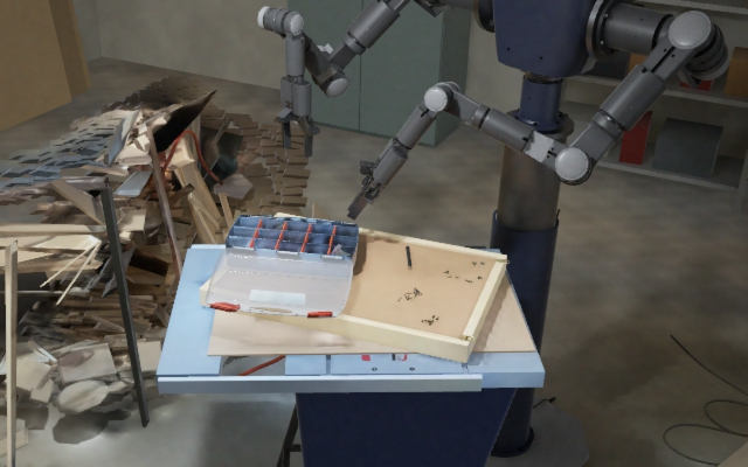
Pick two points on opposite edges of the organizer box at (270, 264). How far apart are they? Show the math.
Actual size: about 29.6 cm
Edges: (217, 261), (352, 271)
Apparent size = sqrt((352 - 217)^2 + (271 - 261)^2) = 135 px
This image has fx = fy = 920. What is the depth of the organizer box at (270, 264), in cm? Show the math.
Depth = focal length * actual size / apparent size = 920 * 29.6 / 135 = 201.7 cm
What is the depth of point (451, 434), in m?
1.94
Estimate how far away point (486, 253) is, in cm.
215.8
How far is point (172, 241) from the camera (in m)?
2.71
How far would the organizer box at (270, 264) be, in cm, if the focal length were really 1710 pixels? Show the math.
Depth = focal length * actual size / apparent size = 1710 * 29.6 / 135 = 374.9 cm
